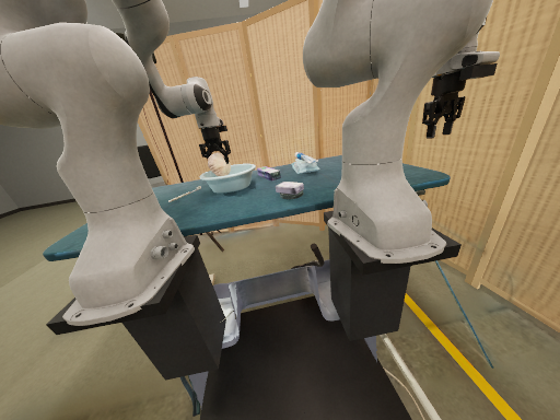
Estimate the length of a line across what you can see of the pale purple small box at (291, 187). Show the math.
True size ≈ 9.9 cm
Edges: (275, 186), (302, 189)
Size in the image = √((302 - 275)² + (189 - 186)²) = 27 px
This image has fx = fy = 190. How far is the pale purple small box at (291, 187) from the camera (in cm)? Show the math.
Depth = focal length × true size / size in the image = 190 × 9.9 / 27 = 69.7 cm
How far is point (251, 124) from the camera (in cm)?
161.8
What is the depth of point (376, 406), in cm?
55.9
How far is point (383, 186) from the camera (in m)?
0.333
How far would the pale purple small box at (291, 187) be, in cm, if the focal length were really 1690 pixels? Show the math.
Depth = focal length × true size / size in the image = 1690 × 9.9 / 27 = 619.7 cm
